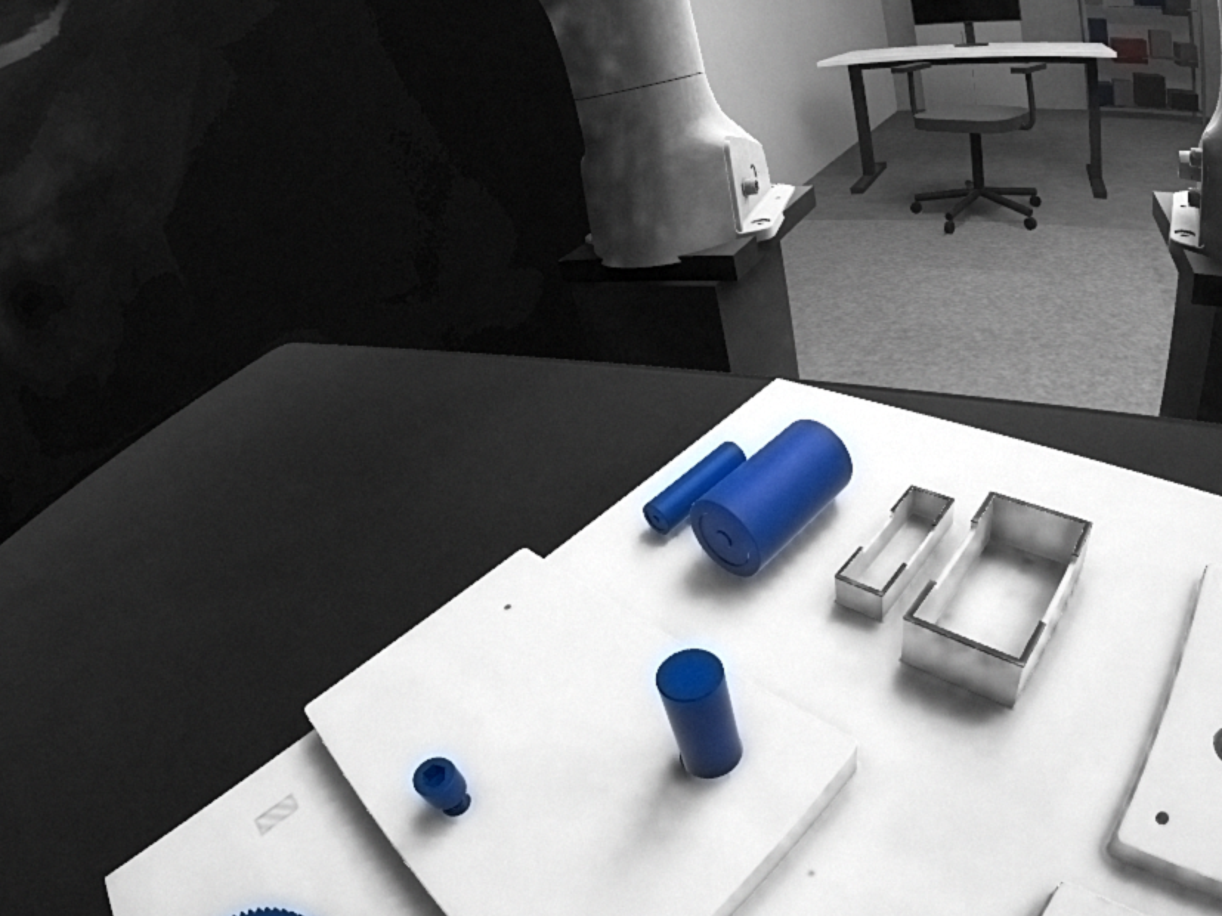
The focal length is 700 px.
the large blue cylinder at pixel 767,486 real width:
32 millimeters
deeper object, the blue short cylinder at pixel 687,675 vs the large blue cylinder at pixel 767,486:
the large blue cylinder
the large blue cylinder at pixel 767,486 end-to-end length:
65 millimeters
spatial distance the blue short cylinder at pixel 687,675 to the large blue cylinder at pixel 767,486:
96 millimeters
